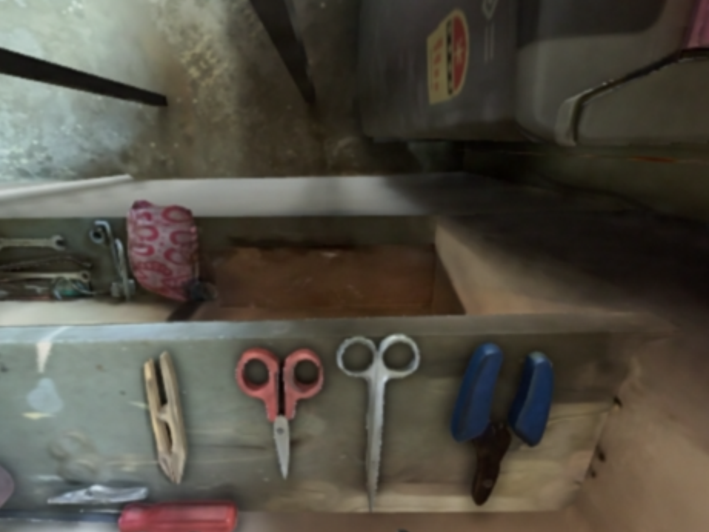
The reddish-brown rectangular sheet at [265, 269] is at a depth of 695 mm.
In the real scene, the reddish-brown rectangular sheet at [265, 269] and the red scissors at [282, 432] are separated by 443 mm, point to point.
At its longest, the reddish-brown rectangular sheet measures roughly 439 mm.
